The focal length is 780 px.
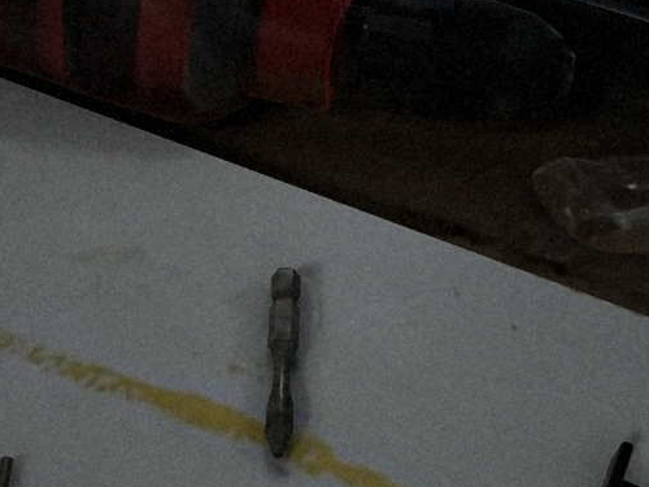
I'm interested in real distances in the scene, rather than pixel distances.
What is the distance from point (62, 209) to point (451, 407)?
11.6cm

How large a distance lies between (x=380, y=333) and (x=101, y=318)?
0.220 feet

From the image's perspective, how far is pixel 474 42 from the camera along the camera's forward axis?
0.754 feet

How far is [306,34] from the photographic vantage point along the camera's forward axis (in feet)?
0.759

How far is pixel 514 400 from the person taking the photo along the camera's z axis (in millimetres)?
175

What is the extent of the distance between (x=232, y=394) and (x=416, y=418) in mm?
41

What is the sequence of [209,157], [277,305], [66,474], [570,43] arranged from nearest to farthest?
[66,474] < [277,305] < [209,157] < [570,43]

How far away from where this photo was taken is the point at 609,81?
0.281 meters

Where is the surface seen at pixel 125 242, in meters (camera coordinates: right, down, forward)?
(-0.052, 0.000, 0.204)

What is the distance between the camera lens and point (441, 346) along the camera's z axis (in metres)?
0.184

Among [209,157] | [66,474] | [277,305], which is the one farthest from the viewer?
[209,157]

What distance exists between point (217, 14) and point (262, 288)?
3.47 inches

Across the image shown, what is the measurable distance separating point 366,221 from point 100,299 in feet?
0.239

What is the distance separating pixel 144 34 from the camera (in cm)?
23.0

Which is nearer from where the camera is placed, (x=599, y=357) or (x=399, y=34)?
(x=599, y=357)

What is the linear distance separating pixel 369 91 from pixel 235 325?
0.300 ft

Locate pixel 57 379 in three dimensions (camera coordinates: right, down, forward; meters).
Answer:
(-0.060, 0.031, 0.174)

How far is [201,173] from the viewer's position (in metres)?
0.223

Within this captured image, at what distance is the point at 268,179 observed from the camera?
22.2 centimetres

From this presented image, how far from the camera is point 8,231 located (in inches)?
8.05

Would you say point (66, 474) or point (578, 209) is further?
point (578, 209)

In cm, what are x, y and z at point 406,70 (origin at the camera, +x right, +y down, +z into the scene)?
(2.5, -5.1, 23.3)

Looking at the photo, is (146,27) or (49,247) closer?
(49,247)
